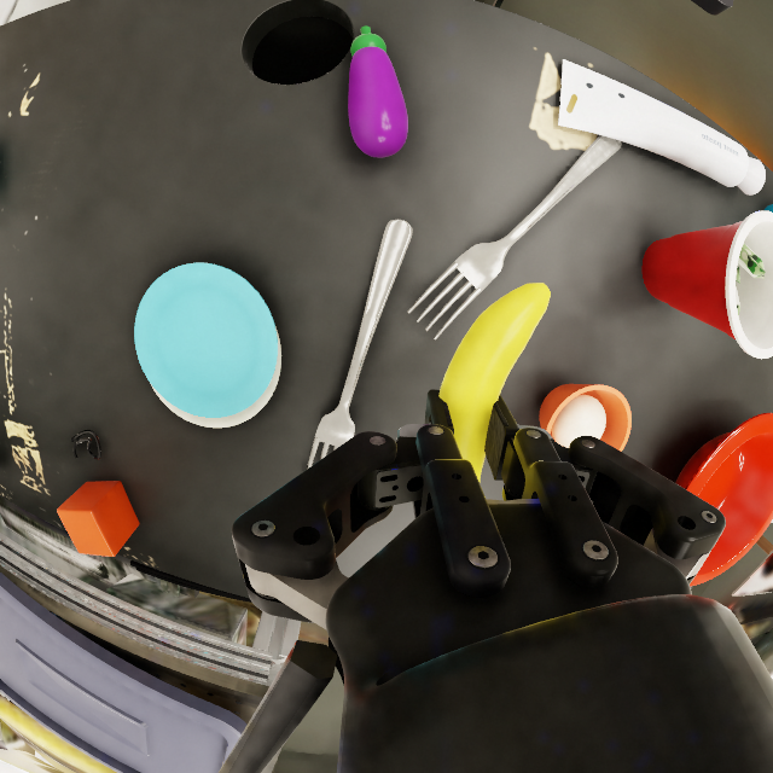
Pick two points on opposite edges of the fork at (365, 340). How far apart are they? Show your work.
True span ≈ 14.8 cm
Edges: (331, 444), (405, 221)
Span in the image = √((405 − 331)² + (444 − 221)²) = 235 px
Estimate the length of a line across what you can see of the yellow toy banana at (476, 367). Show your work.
True span ≈ 2.2 cm
Edges: (452, 358), (505, 379)
Span in the image = √((505 − 452)² + (379 − 358)²) = 57 px
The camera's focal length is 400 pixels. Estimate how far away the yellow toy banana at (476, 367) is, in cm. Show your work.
Distance = focal length × true span / span in the image = 400 × 2.2 / 57 = 15.4 cm
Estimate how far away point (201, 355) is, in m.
0.234
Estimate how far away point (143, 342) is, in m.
0.225
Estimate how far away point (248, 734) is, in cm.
3.8
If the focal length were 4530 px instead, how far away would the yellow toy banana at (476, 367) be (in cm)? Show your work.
Distance = focal length × true span / span in the image = 4530 × 2.2 / 57 = 174.8 cm
